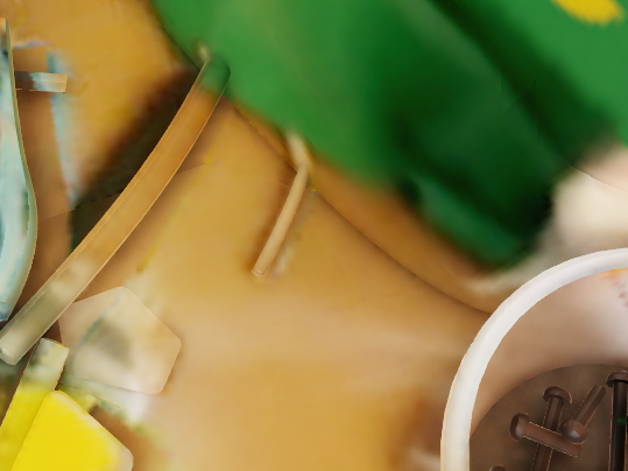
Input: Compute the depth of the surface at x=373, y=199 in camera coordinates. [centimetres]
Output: About 39.6 cm
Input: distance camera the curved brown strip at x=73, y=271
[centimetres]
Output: About 37.1 cm
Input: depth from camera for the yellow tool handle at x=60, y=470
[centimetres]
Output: About 34.7 cm
